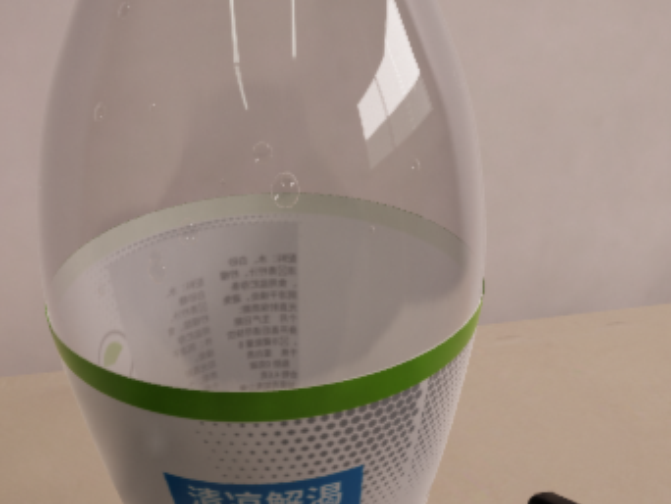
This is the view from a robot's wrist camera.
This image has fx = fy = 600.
Input: Give me the depth of the clear bottle seen at [269, 122].
Output: 5.6 centimeters
Input: Next: depth of the spot at pixel [670, 471] minus depth of the spot at pixel [316, 389].
Output: 16.3 centimeters
Input: Depth of the spot at pixel [246, 461] from the viewer?
Output: 6.7 centimeters
Input: How far would I have to move to get from the clear bottle seen at [269, 122] to the spot at pixel [363, 503] in a straight line?
Output: 5.2 centimeters
